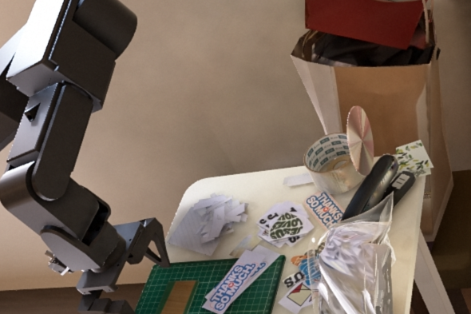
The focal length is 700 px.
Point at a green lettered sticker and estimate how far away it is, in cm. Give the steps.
Position in the image: (272, 232)
Endpoints: (264, 231), (308, 219)
Size in the image = √((308 - 264)² + (231 - 219)²) = 46 px
Real size ≈ 6.8 cm
Distance = focal length × real size / size in the image = 700 × 6.8 / 46 = 103.5 cm
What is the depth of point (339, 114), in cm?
114.8
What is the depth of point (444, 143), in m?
1.24
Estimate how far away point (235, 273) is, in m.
0.97
